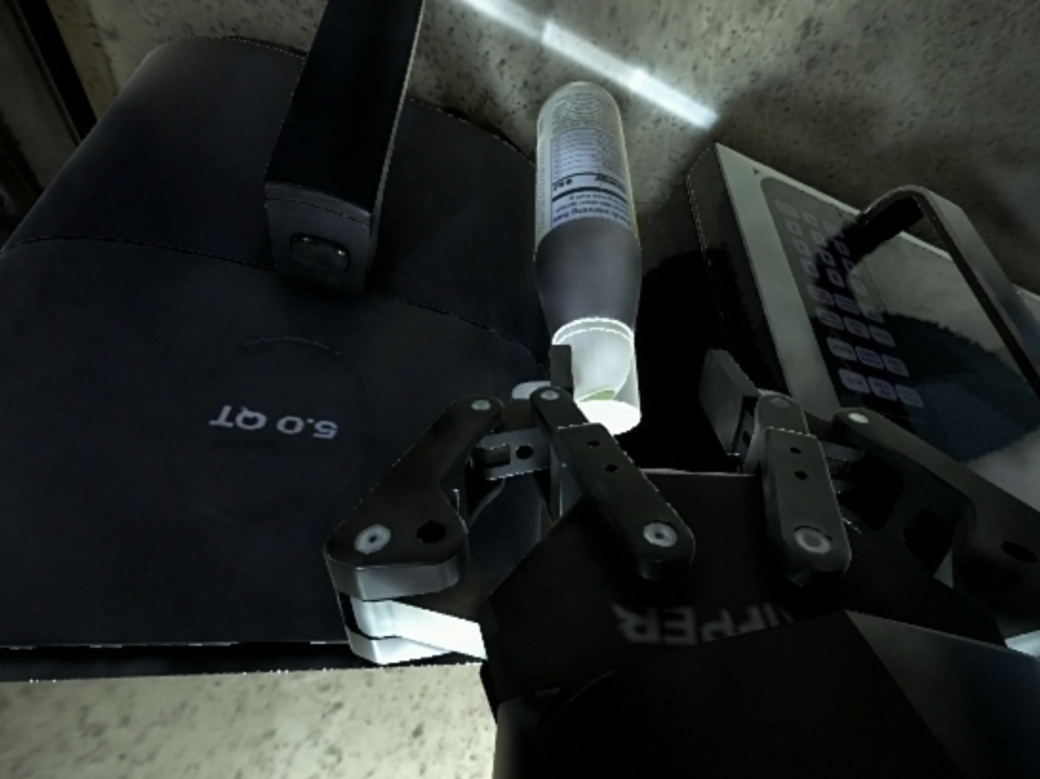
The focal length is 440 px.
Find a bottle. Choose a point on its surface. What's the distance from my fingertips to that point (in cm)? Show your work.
Where the fingertips would meet: at (636, 368), depth ~ 17.2 cm
Bottle: at (570, 199), depth ~ 20.9 cm
Ahead = object depth - fingertip depth = 20.9 - 17.2 = 3.7 cm
Right of the fingertips ~ -2.3 cm
Down from the fingertips ~ -8.0 cm
Total distance = sqrt(ahead**2 + right**2 + down**2) = sqrt(3.7**2 + (-2.3)**2 + (-8.0)**2) = 9.1 cm
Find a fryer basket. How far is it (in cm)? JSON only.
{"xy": [349, 157], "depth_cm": 14.9}
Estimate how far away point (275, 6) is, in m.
0.230
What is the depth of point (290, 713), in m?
0.330
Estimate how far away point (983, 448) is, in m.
0.215
